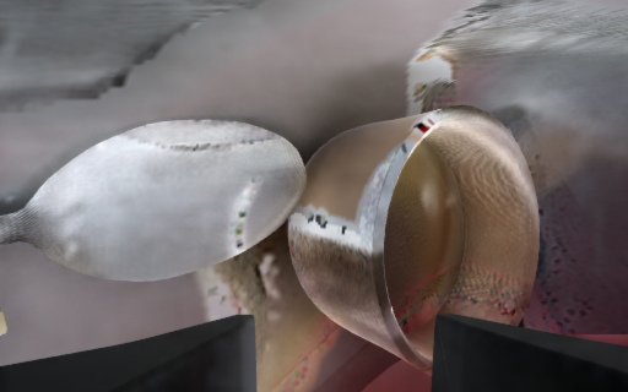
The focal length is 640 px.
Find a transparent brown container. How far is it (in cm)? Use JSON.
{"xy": [412, 240], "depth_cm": 16.2}
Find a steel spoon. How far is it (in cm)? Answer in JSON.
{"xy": [153, 172], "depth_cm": 13.7}
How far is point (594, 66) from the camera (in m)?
0.191
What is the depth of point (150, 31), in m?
0.104
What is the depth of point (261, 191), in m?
0.150
